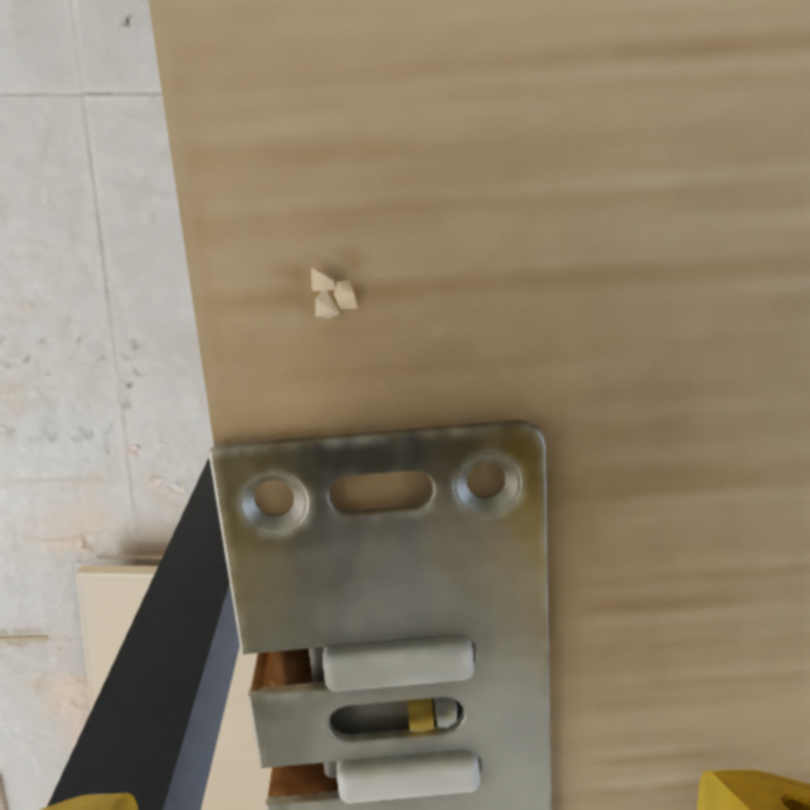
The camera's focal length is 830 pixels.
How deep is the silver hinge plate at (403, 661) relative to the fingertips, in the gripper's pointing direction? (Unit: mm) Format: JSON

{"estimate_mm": 12}

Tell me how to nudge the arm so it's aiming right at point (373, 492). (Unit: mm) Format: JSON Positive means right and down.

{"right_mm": -5, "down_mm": -32}

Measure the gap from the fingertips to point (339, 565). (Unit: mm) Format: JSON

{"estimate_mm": 29}

